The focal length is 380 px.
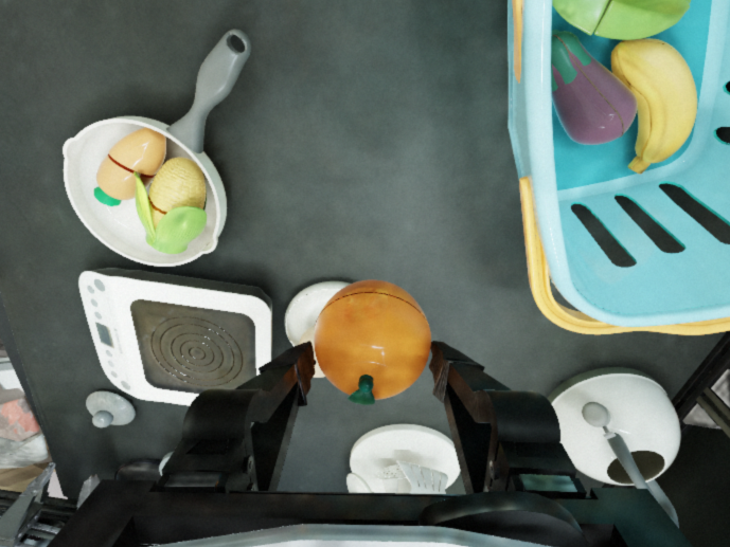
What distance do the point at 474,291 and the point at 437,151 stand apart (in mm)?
137

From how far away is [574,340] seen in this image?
0.38 m

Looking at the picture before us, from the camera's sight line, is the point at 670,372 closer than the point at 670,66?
No

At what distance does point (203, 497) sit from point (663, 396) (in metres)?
0.43

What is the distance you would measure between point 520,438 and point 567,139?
24.6 cm

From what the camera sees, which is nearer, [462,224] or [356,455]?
[462,224]

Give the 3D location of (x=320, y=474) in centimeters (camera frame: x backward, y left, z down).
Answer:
(-51.4, 5.9, 27.0)

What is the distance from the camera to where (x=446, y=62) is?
10.21 inches

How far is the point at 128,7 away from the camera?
0.836 ft

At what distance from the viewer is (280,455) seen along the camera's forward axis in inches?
5.98

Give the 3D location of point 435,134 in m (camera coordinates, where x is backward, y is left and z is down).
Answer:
(-0.284, -0.055, -0.107)

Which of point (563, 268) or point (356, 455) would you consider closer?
point (563, 268)

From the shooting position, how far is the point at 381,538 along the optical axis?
76mm

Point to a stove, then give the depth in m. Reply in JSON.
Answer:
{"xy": [165, 363], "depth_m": 0.377}

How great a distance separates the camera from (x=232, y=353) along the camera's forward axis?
366 mm

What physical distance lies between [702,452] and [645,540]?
436mm

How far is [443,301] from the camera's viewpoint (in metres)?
0.36

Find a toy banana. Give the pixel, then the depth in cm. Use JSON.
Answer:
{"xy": [658, 124], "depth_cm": 24.4}

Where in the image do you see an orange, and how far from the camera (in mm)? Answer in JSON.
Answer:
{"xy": [397, 336], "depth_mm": 167}

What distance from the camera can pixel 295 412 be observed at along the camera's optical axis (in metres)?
0.17

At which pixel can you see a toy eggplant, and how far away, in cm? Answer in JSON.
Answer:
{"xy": [588, 107], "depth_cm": 23.2}
